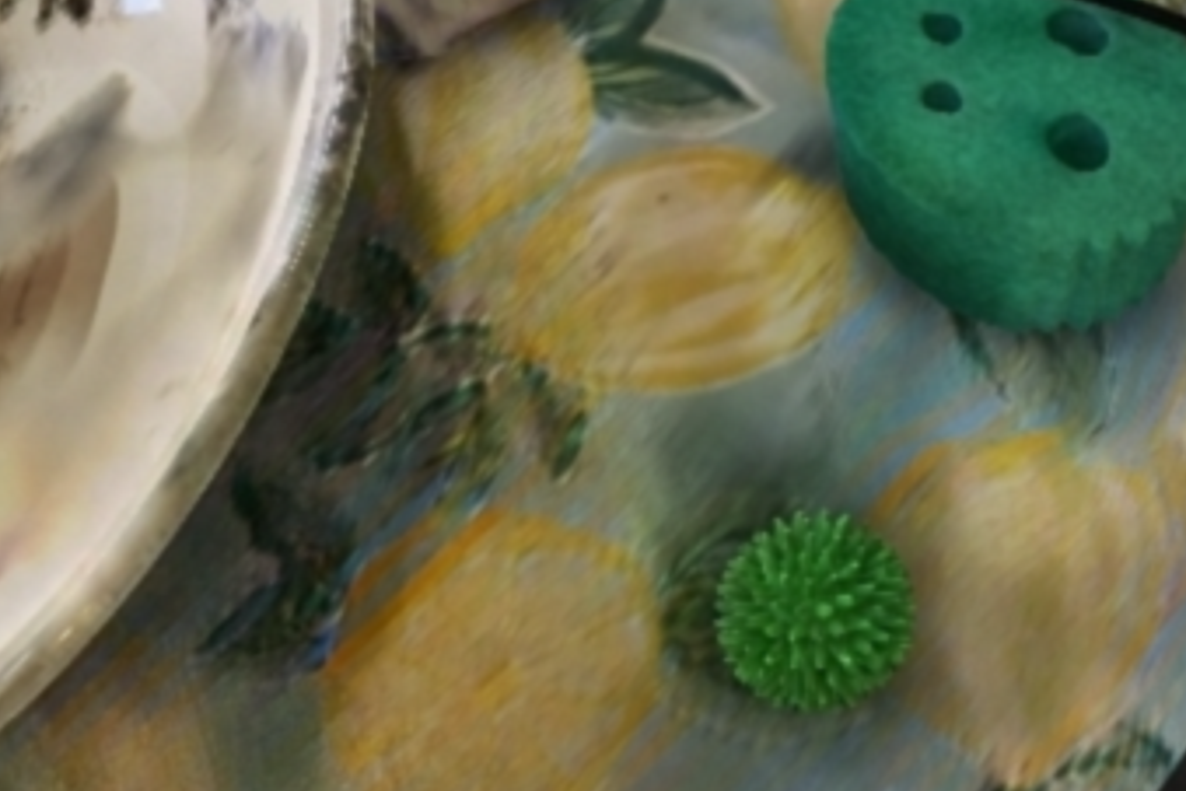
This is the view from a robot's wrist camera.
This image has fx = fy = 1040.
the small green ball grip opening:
38 mm
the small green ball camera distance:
185 mm
